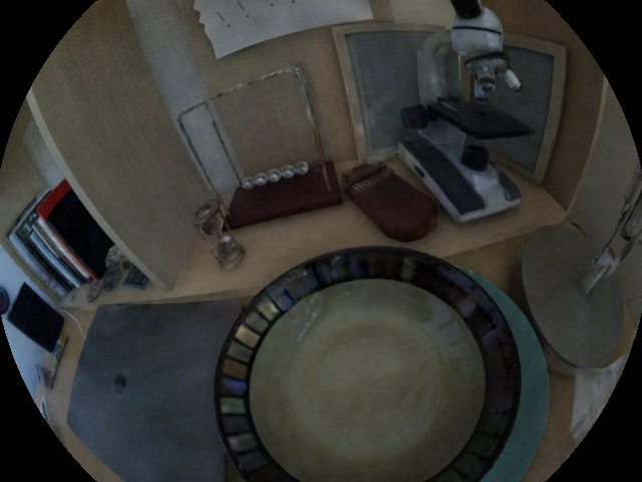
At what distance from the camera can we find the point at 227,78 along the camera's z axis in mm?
265

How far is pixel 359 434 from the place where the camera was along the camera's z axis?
11.7 centimetres

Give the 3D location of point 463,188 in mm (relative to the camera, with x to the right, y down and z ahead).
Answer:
(165, -61, 221)

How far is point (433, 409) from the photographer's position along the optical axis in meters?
0.114

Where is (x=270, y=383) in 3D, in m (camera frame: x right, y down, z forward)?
(-0.039, 0.110, 0.149)

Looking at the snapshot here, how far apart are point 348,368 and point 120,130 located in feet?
1.202

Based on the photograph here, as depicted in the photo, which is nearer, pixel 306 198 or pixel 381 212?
pixel 381 212

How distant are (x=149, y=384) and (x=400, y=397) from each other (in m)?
0.253

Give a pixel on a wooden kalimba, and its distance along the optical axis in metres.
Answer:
(401, 206), 0.241 metres

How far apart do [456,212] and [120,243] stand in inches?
15.06

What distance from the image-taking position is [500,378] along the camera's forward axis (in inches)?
3.51

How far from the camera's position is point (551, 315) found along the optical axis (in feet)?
0.389

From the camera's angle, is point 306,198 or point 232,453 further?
point 306,198

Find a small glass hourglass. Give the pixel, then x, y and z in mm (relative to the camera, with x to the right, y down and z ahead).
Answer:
(208, 222), at (-122, -20, 224)

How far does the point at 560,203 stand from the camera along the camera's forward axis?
0.660ft

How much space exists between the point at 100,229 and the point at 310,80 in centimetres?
52.7

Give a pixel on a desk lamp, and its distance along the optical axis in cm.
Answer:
[571, 269], 13.1 cm

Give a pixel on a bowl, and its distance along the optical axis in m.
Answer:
(379, 402), 0.134 m

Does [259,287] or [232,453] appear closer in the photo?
[232,453]

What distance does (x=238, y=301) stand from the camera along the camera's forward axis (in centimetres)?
22.2

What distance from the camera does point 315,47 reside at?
246mm
